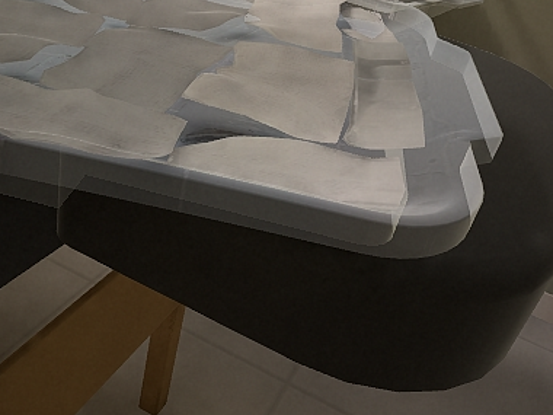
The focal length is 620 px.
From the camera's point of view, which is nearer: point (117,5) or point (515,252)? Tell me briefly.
Of point (515,252) and point (117,5), the one nearer the lens is point (515,252).
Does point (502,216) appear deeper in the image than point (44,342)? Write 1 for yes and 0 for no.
0
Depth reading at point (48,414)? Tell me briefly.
Point (48,414) sits 69 centimeters from the camera.
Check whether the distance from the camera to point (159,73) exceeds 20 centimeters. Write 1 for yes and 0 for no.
1
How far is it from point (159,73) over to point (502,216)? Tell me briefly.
As the crow flies, point (159,73) to point (502,216) is 18 centimeters.
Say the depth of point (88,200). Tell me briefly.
The distance from the camera to point (88,200) is 29 centimeters.
